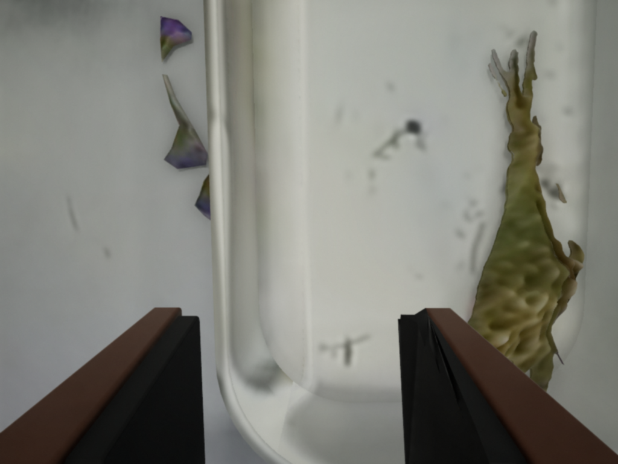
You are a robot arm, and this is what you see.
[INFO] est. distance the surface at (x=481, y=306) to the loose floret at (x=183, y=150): 14 cm
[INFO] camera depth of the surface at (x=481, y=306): 20 cm
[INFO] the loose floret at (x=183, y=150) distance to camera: 21 cm
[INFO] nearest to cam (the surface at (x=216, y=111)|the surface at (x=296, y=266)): The surface at (x=216, y=111)
